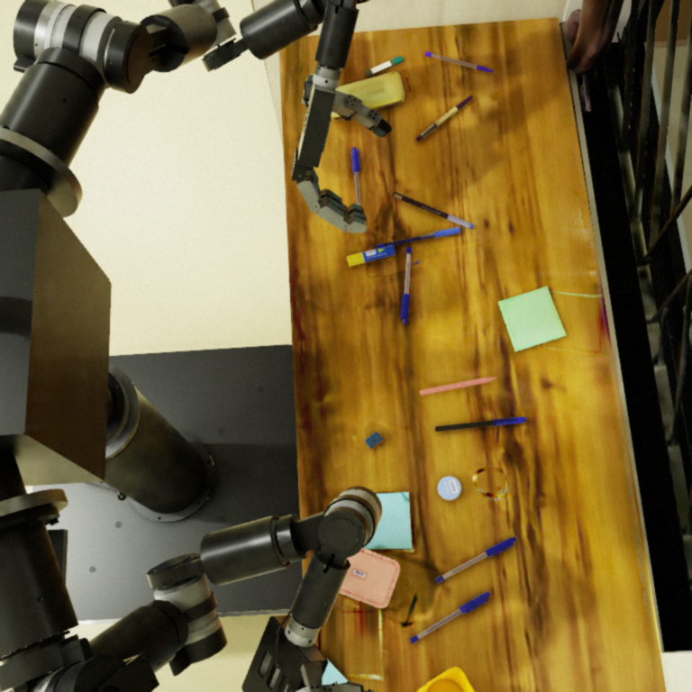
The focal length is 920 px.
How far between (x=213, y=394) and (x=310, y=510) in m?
0.568

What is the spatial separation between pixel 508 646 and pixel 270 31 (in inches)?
40.96

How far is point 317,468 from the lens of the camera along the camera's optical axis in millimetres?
1535

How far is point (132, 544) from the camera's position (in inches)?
75.20

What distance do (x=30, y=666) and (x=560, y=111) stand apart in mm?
1320

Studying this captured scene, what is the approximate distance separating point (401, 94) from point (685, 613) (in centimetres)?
104.6

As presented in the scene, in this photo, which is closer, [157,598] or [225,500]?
[157,598]

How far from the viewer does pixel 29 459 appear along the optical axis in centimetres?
106.6

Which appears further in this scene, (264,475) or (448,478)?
(264,475)

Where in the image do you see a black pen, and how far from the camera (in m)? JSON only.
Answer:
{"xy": [513, 419], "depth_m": 1.535}

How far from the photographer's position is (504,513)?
4.913ft

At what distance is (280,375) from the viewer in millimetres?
2011

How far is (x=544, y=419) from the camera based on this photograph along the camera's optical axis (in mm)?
1543

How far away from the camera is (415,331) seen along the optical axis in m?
1.604

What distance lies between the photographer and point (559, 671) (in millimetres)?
1417

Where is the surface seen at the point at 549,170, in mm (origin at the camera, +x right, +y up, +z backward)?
(374, 323, -1689)

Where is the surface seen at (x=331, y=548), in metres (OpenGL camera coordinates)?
(-0.019, -0.260, -1.177)

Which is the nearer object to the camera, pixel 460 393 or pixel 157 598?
pixel 157 598
